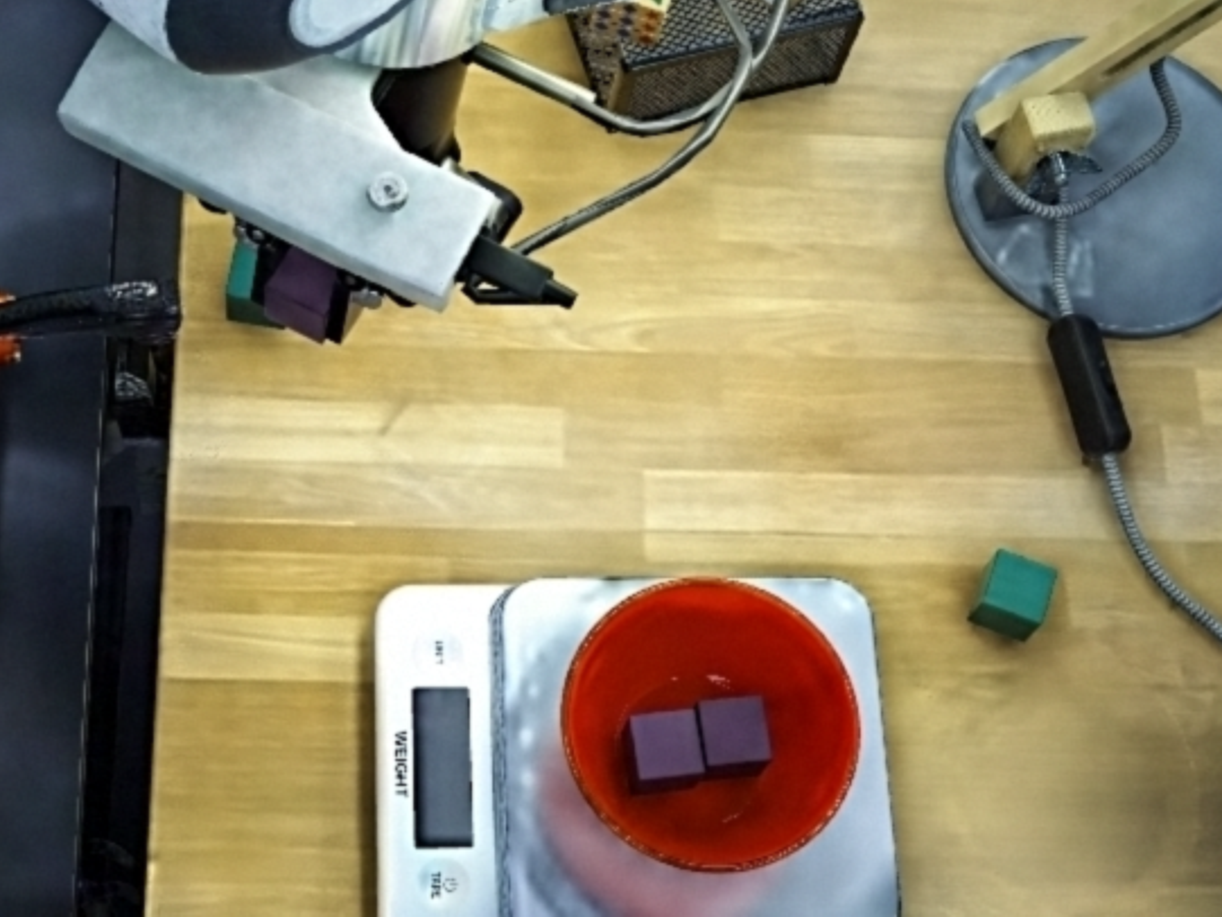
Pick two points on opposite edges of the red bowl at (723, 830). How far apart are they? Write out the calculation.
Real span ≈ 11.2 cm
Edges: (560, 726), (860, 726)
Apparent span = 860 − 560 = 300 px
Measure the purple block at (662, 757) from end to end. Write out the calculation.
Real span ≈ 3.2 cm
Edges: (657, 711), (667, 792)
Apparent span = √((667 − 657)² + (792 − 711)²) = 82 px
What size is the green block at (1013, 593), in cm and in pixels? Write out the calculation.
Real span ≈ 3.3 cm
Edges: (1000, 632), (1025, 558)
Apparent span = √((1025 − 1000)² + (632 − 558)²) = 78 px
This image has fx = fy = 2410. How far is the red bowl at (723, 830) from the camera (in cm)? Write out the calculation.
Distance = focal length × real span ÷ apparent span = 2410 × 11.2 ÷ 300 = 90.0 cm
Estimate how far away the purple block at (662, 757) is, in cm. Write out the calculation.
Distance = focal length × real span ÷ apparent span = 2410 × 3.2 ÷ 82 = 94.0 cm
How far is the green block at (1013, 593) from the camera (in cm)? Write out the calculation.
Distance = focal length × real span ÷ apparent span = 2410 × 3.3 ÷ 78 = 102.0 cm
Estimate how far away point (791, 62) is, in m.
1.059
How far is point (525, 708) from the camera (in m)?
0.937
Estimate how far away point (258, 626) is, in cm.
96.7
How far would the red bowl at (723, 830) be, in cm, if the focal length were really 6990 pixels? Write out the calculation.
Distance = focal length × real span ÷ apparent span = 6990 × 11.2 ÷ 300 = 261.0 cm
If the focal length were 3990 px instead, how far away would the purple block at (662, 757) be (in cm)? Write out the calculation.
Distance = focal length × real span ÷ apparent span = 3990 × 3.2 ÷ 82 = 155.7 cm
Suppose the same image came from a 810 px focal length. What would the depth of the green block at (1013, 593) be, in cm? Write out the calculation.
Distance = focal length × real span ÷ apparent span = 810 × 3.3 ÷ 78 = 34.3 cm
